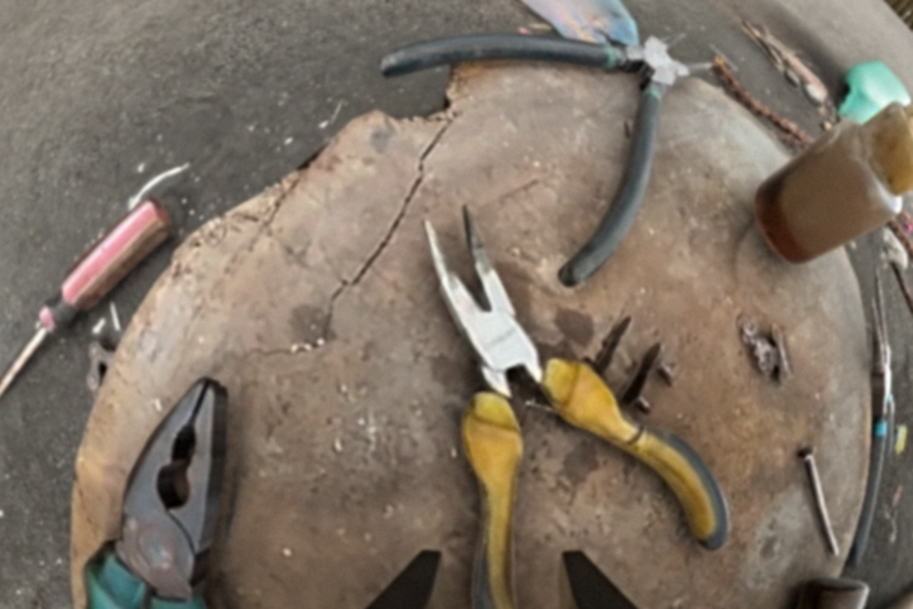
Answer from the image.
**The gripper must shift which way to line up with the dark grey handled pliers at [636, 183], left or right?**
Right

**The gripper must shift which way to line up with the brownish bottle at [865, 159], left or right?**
Right

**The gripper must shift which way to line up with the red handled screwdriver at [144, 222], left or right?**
Left

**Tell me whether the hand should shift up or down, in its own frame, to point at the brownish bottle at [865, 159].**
Up

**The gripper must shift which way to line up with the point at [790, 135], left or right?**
Right

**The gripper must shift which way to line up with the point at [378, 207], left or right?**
Left

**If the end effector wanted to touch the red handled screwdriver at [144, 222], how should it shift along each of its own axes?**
Left by 0.140 m, up by 0.073 m, forward by 0.062 m

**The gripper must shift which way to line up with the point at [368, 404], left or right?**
Left

